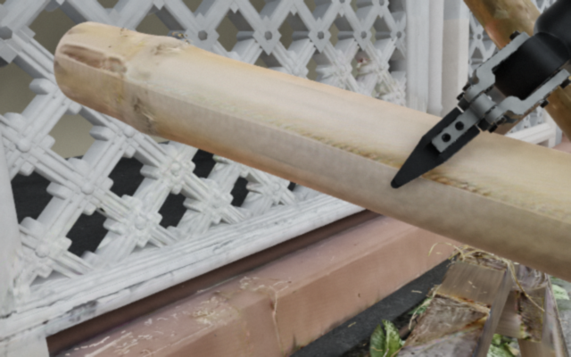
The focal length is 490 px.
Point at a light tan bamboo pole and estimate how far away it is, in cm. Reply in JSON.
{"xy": [228, 113], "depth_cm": 35.5}
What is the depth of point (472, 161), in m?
0.301
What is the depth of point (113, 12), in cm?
66.4
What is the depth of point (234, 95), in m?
0.355
